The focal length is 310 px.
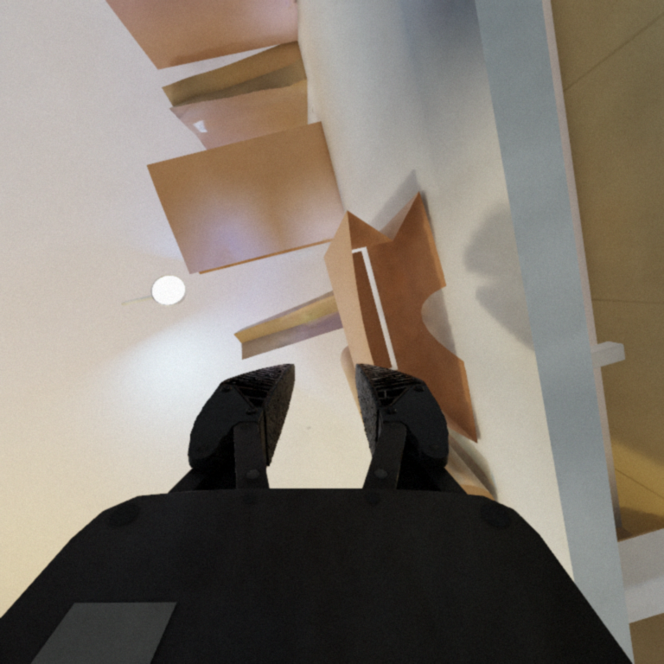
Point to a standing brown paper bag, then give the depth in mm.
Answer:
[411, 284], 324 mm

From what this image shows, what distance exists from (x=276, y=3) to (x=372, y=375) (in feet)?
2.088

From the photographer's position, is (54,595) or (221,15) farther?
(221,15)

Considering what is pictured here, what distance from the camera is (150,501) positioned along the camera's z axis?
0.193 feet

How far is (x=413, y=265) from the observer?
0.979 feet

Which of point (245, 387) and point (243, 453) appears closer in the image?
point (243, 453)

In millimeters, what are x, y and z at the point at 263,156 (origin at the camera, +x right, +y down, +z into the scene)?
(-129, -331, 580)

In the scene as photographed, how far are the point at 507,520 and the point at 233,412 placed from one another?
0.303 ft

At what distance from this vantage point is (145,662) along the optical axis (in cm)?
3.6

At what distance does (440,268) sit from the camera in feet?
0.790

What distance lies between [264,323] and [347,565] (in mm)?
576

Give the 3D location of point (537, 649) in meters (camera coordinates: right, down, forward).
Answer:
(0.025, 0.038, 0.037)

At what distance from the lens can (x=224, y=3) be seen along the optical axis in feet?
1.515

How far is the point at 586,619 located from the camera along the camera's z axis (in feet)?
0.132

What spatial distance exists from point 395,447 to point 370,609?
5.7 centimetres

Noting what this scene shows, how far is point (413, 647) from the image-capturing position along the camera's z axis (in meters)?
0.037

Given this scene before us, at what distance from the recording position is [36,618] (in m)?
0.040

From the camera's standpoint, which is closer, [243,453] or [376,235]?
[243,453]
